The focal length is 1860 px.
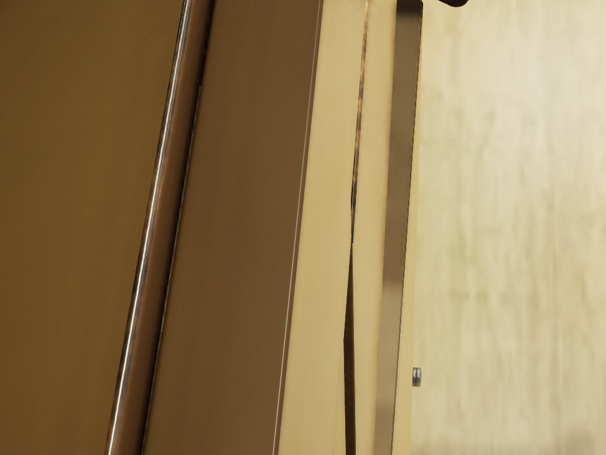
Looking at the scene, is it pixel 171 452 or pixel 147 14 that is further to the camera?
pixel 147 14

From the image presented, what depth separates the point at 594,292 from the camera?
1.639m

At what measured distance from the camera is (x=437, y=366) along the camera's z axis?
1588mm

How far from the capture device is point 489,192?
5.651 feet

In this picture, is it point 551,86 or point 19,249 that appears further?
point 551,86

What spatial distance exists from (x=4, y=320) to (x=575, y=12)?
170.9 cm

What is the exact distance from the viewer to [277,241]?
248 mm

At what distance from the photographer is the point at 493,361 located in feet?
5.216

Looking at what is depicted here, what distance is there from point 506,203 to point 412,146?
973 millimetres

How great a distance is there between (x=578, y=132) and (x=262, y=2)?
1517 millimetres

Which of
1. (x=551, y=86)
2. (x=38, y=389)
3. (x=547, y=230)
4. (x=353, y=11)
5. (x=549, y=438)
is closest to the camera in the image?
(x=38, y=389)

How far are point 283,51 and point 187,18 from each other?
0.064 ft

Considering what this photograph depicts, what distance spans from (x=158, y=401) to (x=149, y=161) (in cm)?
3.2

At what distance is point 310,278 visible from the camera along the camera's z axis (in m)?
0.273

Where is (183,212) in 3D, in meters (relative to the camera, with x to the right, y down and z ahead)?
(-0.016, -0.002, 0.252)

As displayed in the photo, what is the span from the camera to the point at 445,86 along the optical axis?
5.966 ft

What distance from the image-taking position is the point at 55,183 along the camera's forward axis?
0.781 feet

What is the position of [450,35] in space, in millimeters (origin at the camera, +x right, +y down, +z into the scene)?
(149, -193, 1868)

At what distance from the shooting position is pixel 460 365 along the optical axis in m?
1.588

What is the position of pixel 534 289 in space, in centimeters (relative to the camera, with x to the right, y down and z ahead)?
(20.5, 5.5, 164.3)

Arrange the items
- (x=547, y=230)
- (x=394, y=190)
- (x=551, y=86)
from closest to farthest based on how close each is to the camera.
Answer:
(x=394, y=190) → (x=547, y=230) → (x=551, y=86)

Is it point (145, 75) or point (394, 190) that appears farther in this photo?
point (394, 190)

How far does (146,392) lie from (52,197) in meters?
0.028
